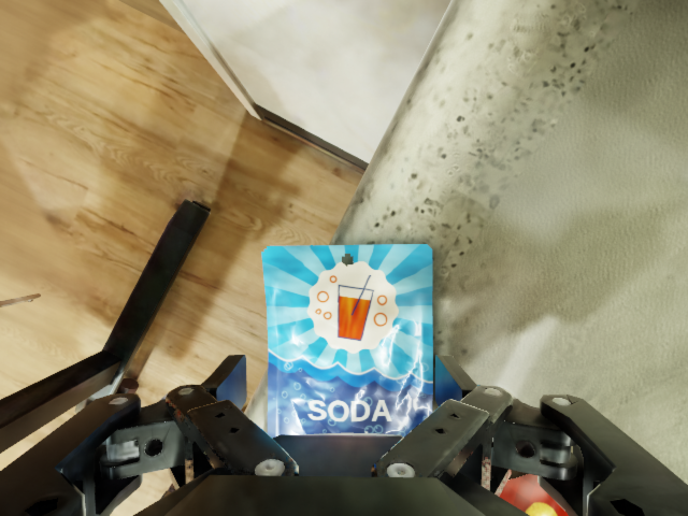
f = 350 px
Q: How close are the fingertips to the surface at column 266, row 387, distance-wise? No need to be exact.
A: 4 cm.
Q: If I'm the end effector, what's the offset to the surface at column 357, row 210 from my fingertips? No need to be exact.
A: 1 cm to the right / 8 cm up / 1 cm forward.
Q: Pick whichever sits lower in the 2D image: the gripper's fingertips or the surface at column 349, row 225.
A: The gripper's fingertips.
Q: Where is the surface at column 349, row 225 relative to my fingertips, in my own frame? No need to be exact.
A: 0 cm to the right / 7 cm up / 1 cm forward.
